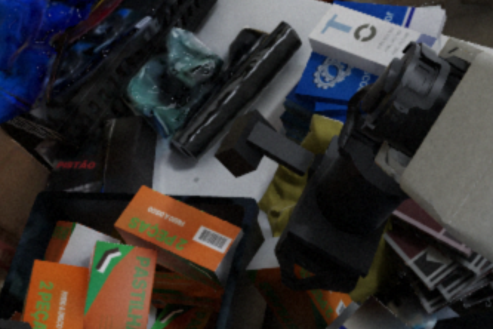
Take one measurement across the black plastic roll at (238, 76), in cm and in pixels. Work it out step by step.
Actual size: about 19.7 cm
Opposite edges: (179, 148), (284, 22)
Size in the image = sqrt((284 - 179)^2 + (148 - 22)^2) = 164 px
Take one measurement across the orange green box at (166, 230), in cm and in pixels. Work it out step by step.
Actual size: about 10.6 cm
Opposite edges: (124, 211), (232, 261)
Size in the image = sqrt((232 - 124)^2 + (261 - 211)^2) = 119 px
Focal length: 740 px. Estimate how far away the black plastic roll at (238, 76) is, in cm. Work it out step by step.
Distance from the camera = focal length * actual size / size in the image = 740 * 19.7 / 164 = 88.9 cm
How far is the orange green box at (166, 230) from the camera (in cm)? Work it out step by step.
Distance from the camera = focal length * actual size / size in the image = 740 * 10.6 / 119 = 65.9 cm
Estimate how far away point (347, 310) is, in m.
0.568
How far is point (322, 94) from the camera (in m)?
0.737
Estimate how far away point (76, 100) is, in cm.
79.0
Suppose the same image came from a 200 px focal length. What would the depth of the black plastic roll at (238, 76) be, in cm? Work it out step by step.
Distance from the camera = focal length * actual size / size in the image = 200 * 19.7 / 164 = 24.0 cm
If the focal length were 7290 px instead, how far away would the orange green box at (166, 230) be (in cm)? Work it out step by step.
Distance from the camera = focal length * actual size / size in the image = 7290 * 10.6 / 119 = 649.4 cm
